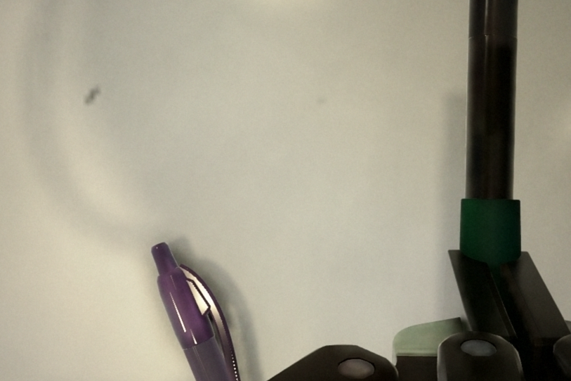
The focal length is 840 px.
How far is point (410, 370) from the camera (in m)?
0.127
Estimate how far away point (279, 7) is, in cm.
26.5
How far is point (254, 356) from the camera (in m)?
0.258
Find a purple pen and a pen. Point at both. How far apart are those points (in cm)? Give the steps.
Purple pen: pixel (182, 289), depth ~ 24.9 cm
Pen: pixel (487, 146), depth ~ 16.0 cm
Difference in the image plane ~ 8.2 cm
Depth difference = 24.9 - 16.0 = 8.9 cm
Distance = sqrt(difference in the image plane**2 + depth difference**2) = sqrt(8.2**2 + 8.9**2) = 12.1 cm
